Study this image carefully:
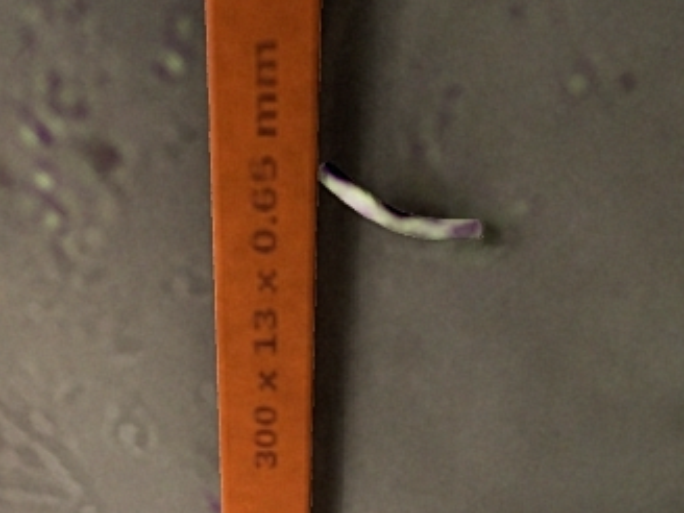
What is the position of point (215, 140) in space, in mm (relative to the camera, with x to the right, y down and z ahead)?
(-18, -16, 100)

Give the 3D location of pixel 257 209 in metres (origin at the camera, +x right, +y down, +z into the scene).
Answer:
(-0.012, -0.006, 0.103)

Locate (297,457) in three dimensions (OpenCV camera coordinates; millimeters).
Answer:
(-8, 32, 114)

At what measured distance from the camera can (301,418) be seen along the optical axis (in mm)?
112

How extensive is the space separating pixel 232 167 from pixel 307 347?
29mm

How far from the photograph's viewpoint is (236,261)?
10.5 centimetres

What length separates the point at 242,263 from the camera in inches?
4.13

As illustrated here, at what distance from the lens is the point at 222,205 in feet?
0.336

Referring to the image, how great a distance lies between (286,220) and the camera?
103 millimetres

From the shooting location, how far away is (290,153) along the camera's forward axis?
10.1 centimetres

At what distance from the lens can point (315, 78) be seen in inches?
3.87

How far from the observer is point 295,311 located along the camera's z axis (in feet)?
0.351

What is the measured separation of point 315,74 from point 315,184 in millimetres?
14

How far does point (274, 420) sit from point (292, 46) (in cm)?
5.5

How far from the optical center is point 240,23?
96mm
